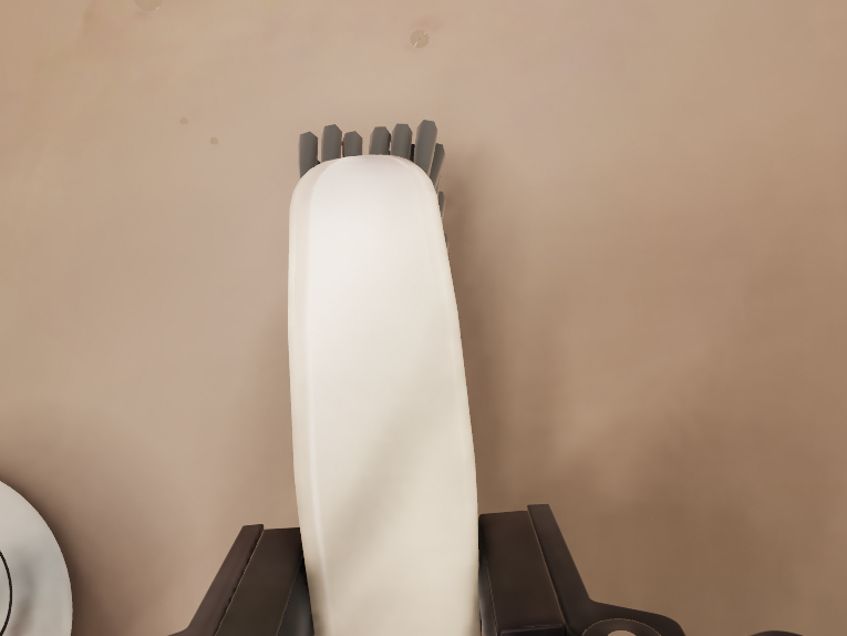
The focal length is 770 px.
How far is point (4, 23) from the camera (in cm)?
24.8
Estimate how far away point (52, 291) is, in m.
0.237
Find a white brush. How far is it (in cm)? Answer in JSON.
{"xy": [367, 363], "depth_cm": 15.2}
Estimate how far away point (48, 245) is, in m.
0.239
